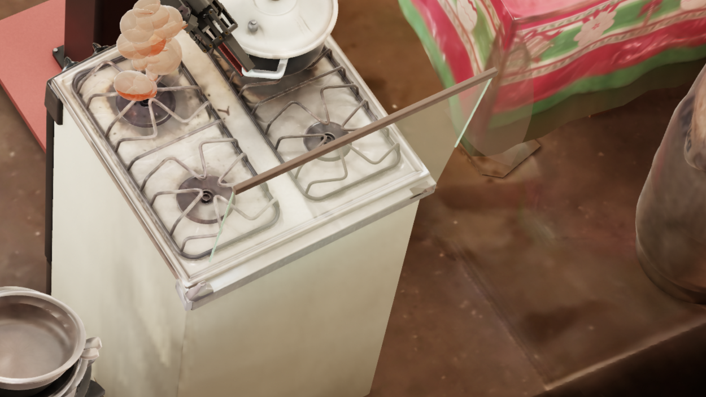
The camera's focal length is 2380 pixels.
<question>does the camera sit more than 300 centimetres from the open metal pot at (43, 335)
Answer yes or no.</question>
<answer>Yes.</answer>
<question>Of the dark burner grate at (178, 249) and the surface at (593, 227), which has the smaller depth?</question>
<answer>The dark burner grate at (178, 249).</answer>
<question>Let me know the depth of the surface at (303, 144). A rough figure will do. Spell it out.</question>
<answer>Four hundred forty-four centimetres.</answer>
